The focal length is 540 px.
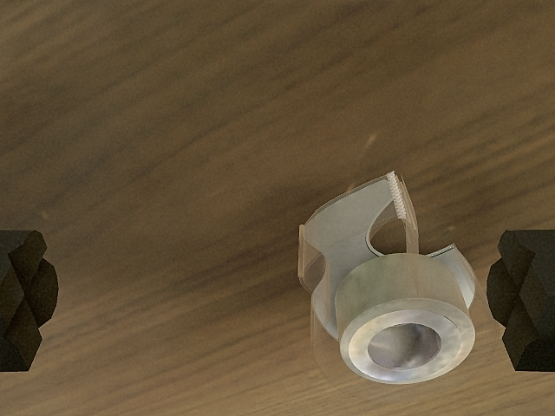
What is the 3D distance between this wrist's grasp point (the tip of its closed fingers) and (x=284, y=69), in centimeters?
6.1

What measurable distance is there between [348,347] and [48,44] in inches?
4.81

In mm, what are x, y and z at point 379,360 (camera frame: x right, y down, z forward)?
(34, 51, 184)

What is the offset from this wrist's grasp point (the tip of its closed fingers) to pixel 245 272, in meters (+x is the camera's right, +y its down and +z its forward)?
(-0.010, 0.014, 0.087)

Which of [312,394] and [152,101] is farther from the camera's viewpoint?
[312,394]

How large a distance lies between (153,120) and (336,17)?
56 millimetres

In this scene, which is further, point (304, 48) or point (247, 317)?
point (247, 317)

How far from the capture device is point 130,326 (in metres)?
0.20

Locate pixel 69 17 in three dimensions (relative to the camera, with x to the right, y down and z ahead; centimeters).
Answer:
(-5.0, -4.6, 13.2)

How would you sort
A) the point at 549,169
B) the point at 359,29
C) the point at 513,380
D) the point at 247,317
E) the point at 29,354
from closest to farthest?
the point at 29,354 → the point at 359,29 → the point at 549,169 → the point at 247,317 → the point at 513,380

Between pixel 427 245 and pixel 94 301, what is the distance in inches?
4.58

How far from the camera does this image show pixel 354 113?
0.483ft

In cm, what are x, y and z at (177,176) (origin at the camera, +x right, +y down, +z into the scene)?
(-2.9, -0.9, 16.0)

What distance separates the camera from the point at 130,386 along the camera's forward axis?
0.22 meters

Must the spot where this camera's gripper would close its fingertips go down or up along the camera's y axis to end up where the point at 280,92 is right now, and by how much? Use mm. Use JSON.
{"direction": "up", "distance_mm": 38}

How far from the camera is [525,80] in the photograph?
0.14m

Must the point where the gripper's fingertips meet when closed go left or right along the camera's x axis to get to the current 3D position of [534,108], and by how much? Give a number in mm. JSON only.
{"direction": "right", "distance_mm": 70}

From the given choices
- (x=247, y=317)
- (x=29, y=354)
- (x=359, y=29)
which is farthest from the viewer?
(x=247, y=317)

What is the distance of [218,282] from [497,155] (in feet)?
0.32

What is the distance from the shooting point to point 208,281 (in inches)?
7.34

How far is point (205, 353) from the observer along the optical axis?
0.21 meters

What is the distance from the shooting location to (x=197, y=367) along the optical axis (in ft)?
0.71

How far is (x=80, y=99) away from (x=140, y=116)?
16 mm

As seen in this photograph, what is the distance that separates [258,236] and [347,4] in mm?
76

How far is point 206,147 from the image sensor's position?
154 mm

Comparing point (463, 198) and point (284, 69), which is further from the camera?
point (463, 198)

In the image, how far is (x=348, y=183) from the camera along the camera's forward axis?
0.16 metres
